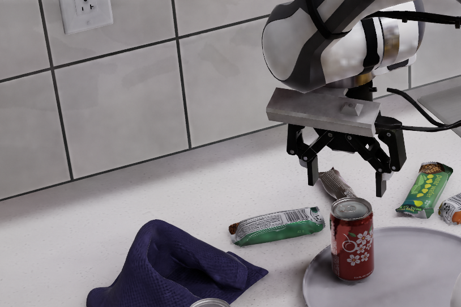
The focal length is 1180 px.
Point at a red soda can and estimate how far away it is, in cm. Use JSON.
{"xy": [353, 211], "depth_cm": 154.7}
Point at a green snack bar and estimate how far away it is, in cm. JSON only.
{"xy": [257, 229], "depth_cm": 168.6}
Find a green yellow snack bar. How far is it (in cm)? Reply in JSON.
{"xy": [432, 173], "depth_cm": 176.4}
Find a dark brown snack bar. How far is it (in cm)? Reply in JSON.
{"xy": [333, 184], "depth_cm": 175.9}
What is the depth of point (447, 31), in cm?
200.4
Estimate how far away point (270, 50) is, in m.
1.281
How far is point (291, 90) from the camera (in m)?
1.404
